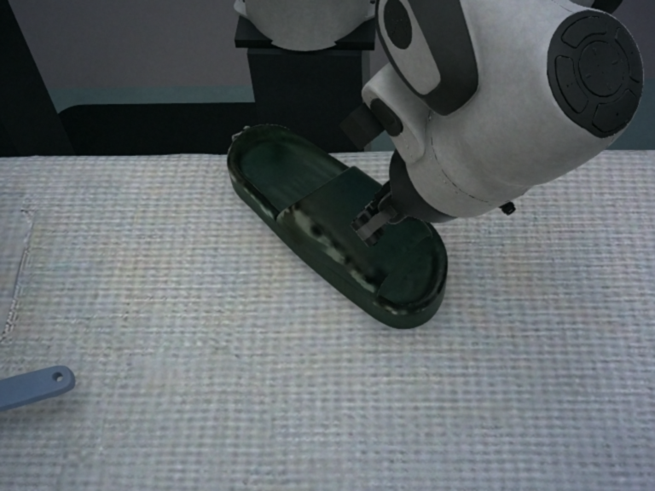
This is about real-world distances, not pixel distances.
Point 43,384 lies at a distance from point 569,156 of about 1.6 ft.
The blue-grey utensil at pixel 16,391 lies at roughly 2.5 ft from the camera.
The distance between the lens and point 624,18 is 7.0 ft.
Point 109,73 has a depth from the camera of 6.9 ft.
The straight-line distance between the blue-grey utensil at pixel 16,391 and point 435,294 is 1.3 ft.
